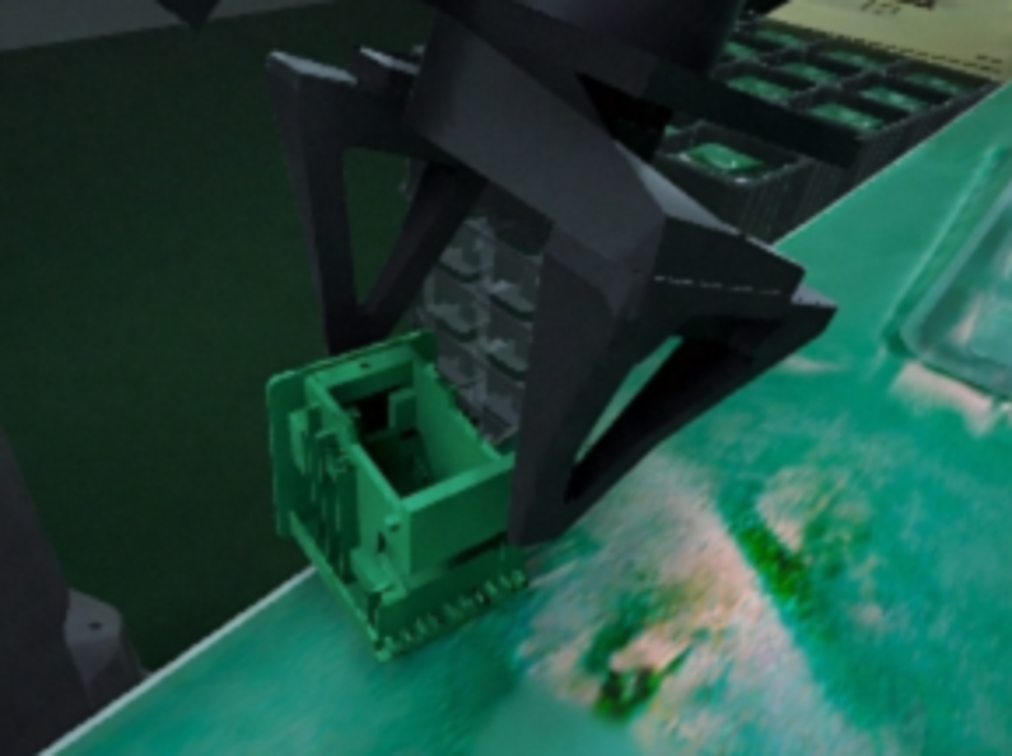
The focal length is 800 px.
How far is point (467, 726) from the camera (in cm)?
19.6
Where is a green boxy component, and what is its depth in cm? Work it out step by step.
Location: (407, 491)
Edge pixels: (323, 360), (466, 622)
Apparent size = √((466 - 323)² + (622 - 360)²) = 298 px
True size ≈ 8.0 cm
Depth = focal length · true size / apparent size = 800 · 8.0 / 298 = 21.5 cm
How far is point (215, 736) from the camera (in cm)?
18.9
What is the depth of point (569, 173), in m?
0.127
